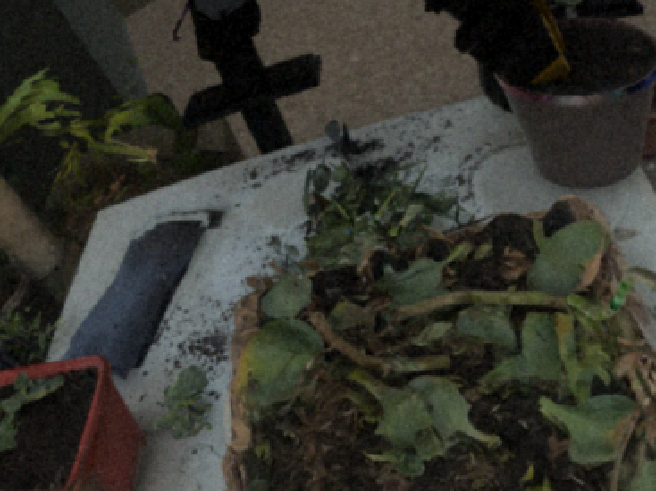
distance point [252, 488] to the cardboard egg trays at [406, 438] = 10.8 cm
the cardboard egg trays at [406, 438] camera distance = 34.5 cm
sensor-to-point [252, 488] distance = 37.6 cm
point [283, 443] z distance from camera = 38.9 cm
